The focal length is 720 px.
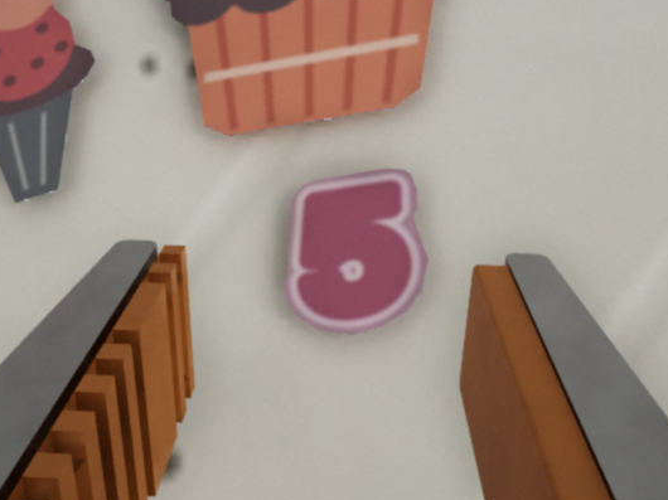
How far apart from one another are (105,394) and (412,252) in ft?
0.214

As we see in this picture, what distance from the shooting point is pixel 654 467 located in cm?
4.2

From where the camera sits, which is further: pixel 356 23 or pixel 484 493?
pixel 356 23

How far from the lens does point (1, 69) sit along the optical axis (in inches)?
4.90

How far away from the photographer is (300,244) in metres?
0.108

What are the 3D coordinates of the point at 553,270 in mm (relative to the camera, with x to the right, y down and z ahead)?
(20, 2, 66)

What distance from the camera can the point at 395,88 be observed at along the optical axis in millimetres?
112

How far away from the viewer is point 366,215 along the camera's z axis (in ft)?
0.353

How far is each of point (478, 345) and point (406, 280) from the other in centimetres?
4.0

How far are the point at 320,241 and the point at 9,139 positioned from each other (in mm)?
57

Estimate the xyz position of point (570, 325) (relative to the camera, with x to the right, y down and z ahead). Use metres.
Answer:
(0.018, 0.006, 0.057)

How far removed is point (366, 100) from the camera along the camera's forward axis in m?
0.112

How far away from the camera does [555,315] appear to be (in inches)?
2.28

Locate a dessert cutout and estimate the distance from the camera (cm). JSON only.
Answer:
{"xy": [27, 115], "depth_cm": 12.1}

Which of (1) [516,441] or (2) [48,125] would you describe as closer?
(1) [516,441]

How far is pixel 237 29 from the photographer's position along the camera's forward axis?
11.9 centimetres

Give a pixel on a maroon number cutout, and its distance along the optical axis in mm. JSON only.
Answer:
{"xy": [380, 255], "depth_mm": 106}

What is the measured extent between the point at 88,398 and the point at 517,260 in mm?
40
